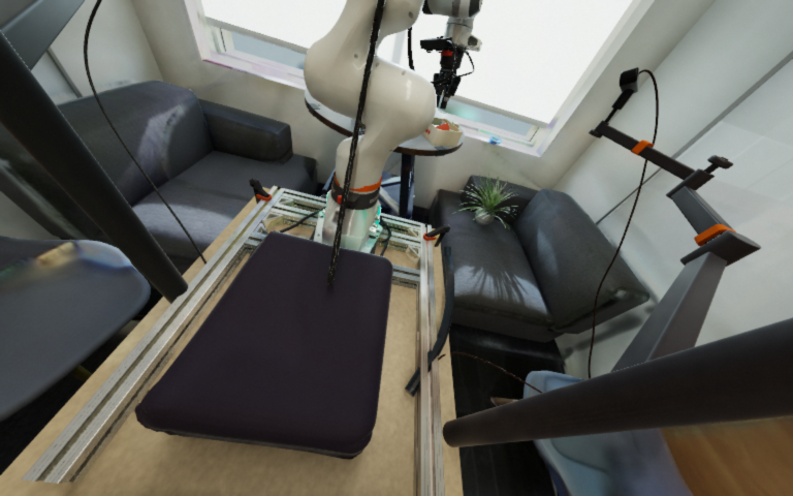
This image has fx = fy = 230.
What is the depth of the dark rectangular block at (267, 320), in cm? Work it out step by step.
Physical size ≈ 32.7 cm
Opposite edges: (251, 444), (280, 232)
Size in the image = √((280 - 251)² + (444 - 232)²) = 214 px
Depth = focal length × physical size / size in the image = 230 × 32.7 / 214 = 35.1 cm
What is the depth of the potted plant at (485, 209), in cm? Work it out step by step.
Physical size ≈ 32.0 cm
Opposite edges: (483, 225), (490, 182)
Size in the image = √((490 - 483)² + (225 - 182)²) = 44 px
Depth = focal length × physical size / size in the image = 230 × 32.0 / 44 = 167.3 cm
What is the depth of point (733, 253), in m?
0.347
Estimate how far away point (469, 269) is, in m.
1.428
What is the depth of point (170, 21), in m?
1.417
